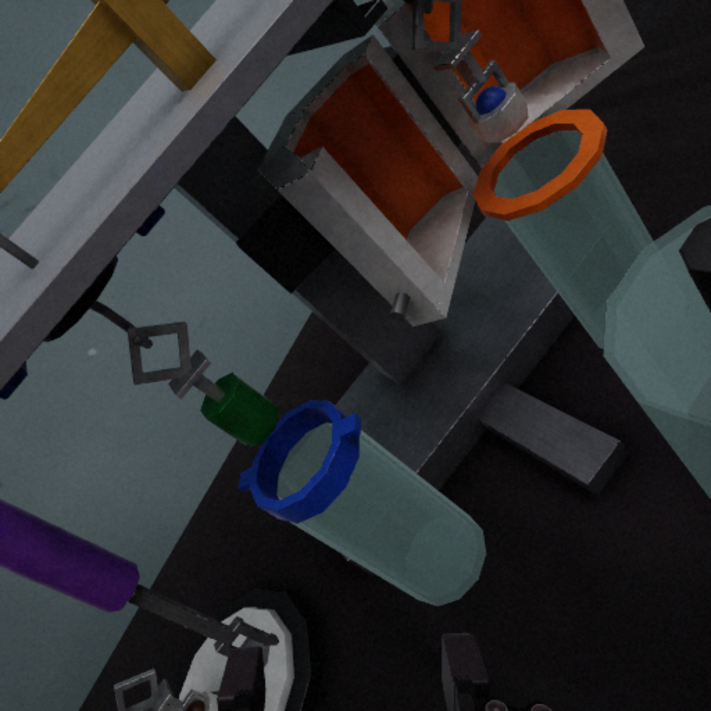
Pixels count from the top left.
[request] How far ahead along the tool axis is pixel 310,515 from the TCP?
a. 6.9cm b. 4.8cm
[reply] a
[request] How far ahead along the tool axis is the transparent tube at 575,222 from the TCP?
a. 5.8cm b. 10.9cm
[reply] b
[request] How far ahead along the tool axis is the small container at 500,117 from the TCP?
a. 21.7cm b. 45.9cm c. 10.3cm
[reply] c
[request] How far ahead along the tool axis is the fork from the TCP?
a. 3.3cm b. 2.1cm c. 5.2cm d. 1.4cm
[reply] a
